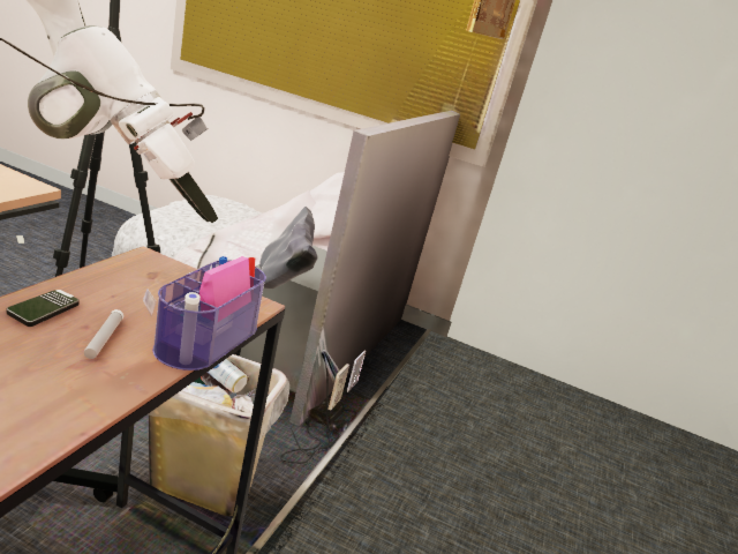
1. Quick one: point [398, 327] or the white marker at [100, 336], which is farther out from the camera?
Point [398, 327].
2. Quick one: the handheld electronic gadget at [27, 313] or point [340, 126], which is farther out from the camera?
Point [340, 126].
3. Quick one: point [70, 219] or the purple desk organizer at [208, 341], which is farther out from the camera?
Point [70, 219].
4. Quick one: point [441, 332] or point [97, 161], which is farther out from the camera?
Point [441, 332].
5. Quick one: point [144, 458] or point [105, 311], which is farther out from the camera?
Point [144, 458].
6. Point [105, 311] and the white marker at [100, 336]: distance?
0.12 m.
